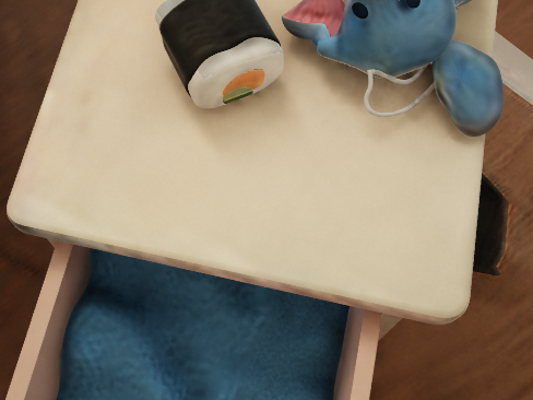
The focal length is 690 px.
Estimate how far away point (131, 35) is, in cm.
24.8
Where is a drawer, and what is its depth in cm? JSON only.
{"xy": [38, 368], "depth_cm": 22.8}
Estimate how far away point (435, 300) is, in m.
0.206
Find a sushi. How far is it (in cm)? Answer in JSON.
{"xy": [215, 24], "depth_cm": 21.5}
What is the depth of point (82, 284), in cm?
26.0
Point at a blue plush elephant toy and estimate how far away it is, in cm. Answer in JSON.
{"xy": [388, 20], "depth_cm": 20.9}
